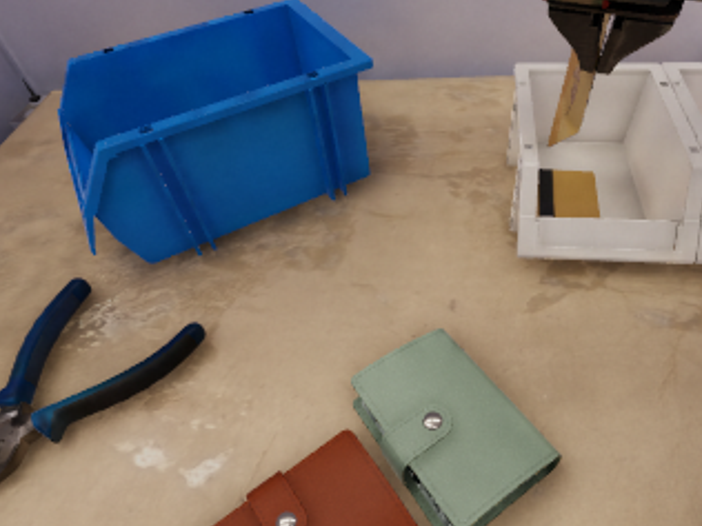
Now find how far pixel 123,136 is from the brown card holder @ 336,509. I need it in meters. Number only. 0.267
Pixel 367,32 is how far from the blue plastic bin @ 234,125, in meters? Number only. 0.267
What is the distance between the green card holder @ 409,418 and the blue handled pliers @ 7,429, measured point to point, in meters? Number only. 0.246
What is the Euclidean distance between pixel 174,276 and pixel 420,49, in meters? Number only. 0.371
